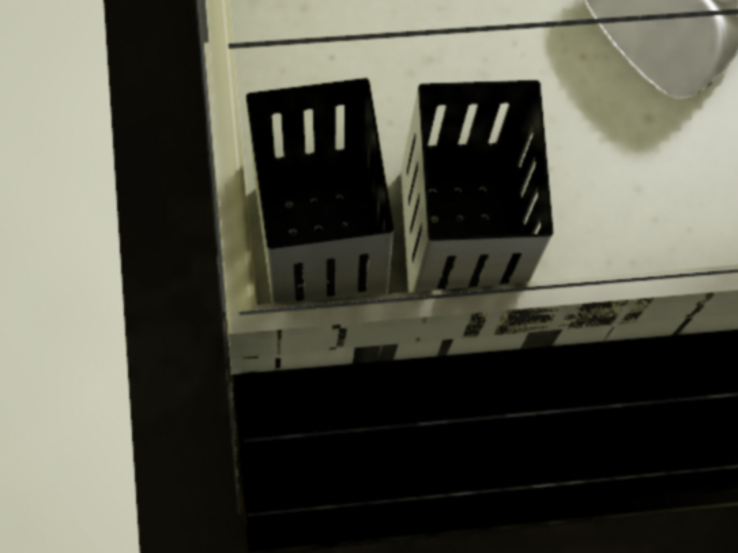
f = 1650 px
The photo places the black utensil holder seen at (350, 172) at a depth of 92 cm.
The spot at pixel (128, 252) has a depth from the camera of 171 cm.
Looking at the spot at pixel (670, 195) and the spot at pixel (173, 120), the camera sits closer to the spot at pixel (670, 195).
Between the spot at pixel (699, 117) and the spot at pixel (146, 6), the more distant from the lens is the spot at pixel (146, 6).
